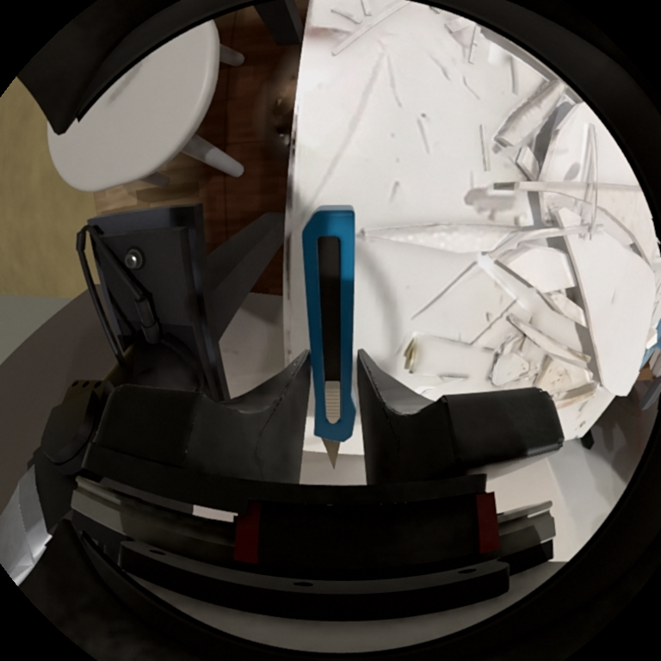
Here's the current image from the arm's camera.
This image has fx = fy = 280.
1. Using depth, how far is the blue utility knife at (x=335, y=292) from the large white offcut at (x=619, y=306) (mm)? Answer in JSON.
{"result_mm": 245}
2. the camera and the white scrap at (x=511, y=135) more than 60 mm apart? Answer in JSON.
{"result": true}
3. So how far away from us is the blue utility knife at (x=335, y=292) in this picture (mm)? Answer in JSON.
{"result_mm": 117}
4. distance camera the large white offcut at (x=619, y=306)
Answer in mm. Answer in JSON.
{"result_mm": 144}
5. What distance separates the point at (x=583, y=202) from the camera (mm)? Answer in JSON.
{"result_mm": 114}
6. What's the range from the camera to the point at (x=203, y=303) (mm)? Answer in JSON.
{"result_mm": 172}
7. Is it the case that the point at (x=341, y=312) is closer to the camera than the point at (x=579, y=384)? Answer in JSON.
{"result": true}
